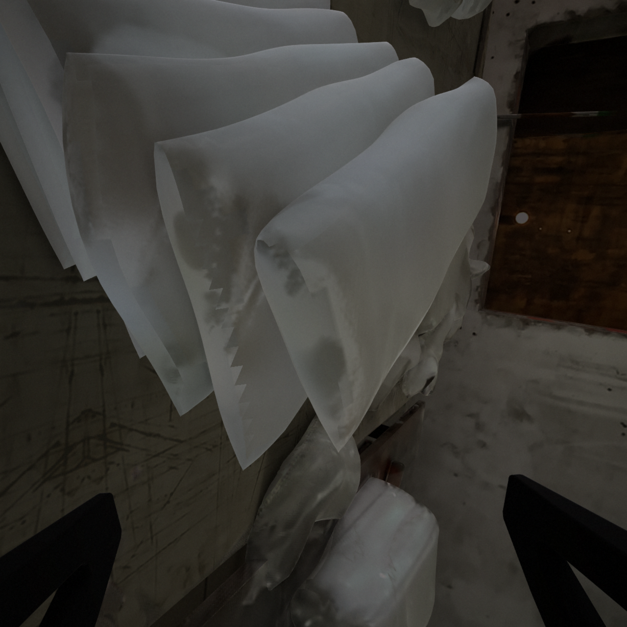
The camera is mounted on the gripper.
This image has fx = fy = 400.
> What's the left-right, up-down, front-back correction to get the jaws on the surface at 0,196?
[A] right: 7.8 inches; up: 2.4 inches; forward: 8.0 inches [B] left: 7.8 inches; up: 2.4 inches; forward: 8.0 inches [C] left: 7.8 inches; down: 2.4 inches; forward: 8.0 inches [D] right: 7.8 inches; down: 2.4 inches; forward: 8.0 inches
[B] left: 7.8 inches; up: 2.4 inches; forward: 8.0 inches
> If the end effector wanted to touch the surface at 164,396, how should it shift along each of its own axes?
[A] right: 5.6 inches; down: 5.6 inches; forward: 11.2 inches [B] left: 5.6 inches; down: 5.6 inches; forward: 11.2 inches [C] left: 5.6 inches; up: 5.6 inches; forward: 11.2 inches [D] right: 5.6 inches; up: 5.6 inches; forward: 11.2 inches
[B] left: 5.6 inches; down: 5.6 inches; forward: 11.2 inches
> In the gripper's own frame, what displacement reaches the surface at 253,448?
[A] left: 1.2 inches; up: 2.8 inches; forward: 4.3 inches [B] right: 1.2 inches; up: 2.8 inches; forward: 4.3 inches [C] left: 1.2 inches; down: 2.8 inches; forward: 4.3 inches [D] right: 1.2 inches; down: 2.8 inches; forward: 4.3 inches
[C] left: 1.2 inches; down: 2.8 inches; forward: 4.3 inches
